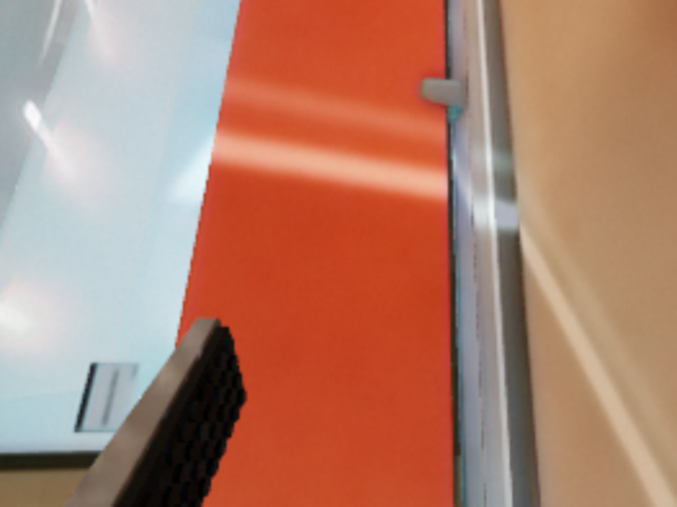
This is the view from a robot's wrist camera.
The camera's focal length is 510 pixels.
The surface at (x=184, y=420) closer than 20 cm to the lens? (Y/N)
Y

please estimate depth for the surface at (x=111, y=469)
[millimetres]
82 mm.

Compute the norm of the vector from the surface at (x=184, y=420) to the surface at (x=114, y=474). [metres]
Somewhere around 0.012 m.

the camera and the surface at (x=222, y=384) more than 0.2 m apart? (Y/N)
N

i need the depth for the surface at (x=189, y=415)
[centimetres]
Roughly 9.2 cm from the viewpoint.

